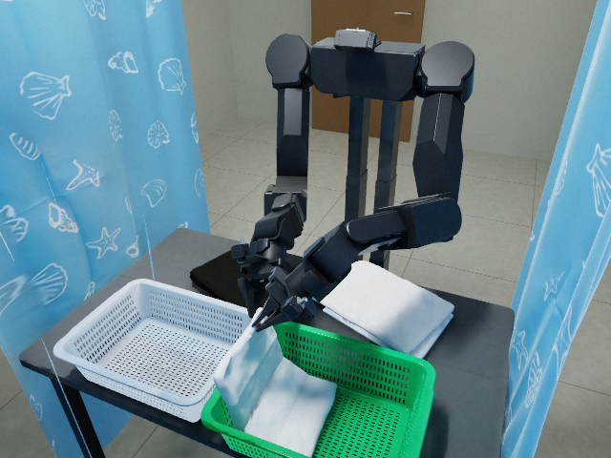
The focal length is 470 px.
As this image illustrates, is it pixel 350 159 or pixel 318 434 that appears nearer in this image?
pixel 318 434

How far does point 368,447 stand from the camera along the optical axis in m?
0.84

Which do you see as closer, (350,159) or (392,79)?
(392,79)

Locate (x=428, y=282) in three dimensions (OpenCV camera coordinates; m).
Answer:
(0.628, 0.276, 2.424)

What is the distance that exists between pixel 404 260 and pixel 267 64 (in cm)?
162.3

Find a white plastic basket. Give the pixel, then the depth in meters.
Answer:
(189,413), 0.861 meters

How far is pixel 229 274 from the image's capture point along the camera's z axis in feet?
3.98

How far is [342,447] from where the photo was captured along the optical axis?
33.26 inches

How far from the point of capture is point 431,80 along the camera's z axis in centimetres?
106.7

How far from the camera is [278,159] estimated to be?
126.6 centimetres

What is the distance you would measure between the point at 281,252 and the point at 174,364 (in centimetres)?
34.2

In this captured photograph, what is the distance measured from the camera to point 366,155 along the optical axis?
145.7 centimetres

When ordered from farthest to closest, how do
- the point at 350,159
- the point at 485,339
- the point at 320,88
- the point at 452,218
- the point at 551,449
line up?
the point at 551,449
the point at 350,159
the point at 320,88
the point at 485,339
the point at 452,218

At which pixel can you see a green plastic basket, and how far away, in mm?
(401, 446), 844 mm

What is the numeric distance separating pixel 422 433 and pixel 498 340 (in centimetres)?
41.2

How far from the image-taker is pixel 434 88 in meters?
1.06

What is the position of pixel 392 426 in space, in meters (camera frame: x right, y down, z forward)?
(0.164, 0.370, 0.889)

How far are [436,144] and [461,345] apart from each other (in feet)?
1.48

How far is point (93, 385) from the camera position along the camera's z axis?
97.8cm
